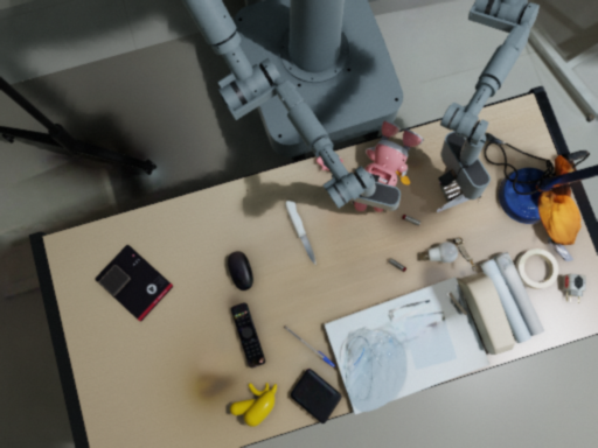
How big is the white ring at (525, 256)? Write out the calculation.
Physical size ≈ 10.7 cm
Opposite edges: (519, 277), (555, 259)
Size in pixels = √((555 - 519)² + (277 - 259)²) = 40 px
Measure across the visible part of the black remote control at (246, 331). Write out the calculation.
Physical size ≈ 16.4 cm
Opposite edges: (237, 304), (258, 366)
Size in pixels = √((258 - 237)² + (366 - 304)²) = 65 px
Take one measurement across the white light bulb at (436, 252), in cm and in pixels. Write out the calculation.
Physical size ≈ 9.0 cm
Opposite edges: (421, 252), (457, 252)
Size in pixels = 457 - 421 = 36 px
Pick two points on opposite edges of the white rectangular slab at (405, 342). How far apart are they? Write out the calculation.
Physical size ≈ 23.3 cm
Opposite edges: (390, 300), (422, 389)
Size in pixels = √((422 - 390)² + (389 - 300)²) = 95 px
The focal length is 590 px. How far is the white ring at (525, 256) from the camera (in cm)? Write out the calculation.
Distance from the camera = focal length · physical size / size in pixels = 590 · 10.7 / 40 = 157.8 cm
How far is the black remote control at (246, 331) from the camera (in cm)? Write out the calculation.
Distance from the camera = focal length · physical size / size in pixels = 590 · 16.4 / 65 = 148.9 cm
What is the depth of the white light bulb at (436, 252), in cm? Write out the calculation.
Distance from the camera = focal length · physical size / size in pixels = 590 · 9.0 / 36 = 147.5 cm
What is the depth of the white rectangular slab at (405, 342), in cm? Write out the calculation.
Distance from the camera = focal length · physical size / size in pixels = 590 · 23.3 / 95 = 144.7 cm
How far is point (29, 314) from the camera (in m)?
2.282
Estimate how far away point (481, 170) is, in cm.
139.6
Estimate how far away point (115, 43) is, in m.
2.503
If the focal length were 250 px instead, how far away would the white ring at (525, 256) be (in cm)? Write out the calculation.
Distance from the camera = focal length · physical size / size in pixels = 250 · 10.7 / 40 = 66.9 cm
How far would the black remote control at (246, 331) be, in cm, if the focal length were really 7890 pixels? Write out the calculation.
Distance from the camera = focal length · physical size / size in pixels = 7890 · 16.4 / 65 = 1990.7 cm
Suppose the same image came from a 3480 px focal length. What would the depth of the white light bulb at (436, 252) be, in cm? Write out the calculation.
Distance from the camera = focal length · physical size / size in pixels = 3480 · 9.0 / 36 = 870.0 cm
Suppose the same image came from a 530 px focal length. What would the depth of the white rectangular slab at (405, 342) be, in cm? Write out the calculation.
Distance from the camera = focal length · physical size / size in pixels = 530 · 23.3 / 95 = 130.0 cm
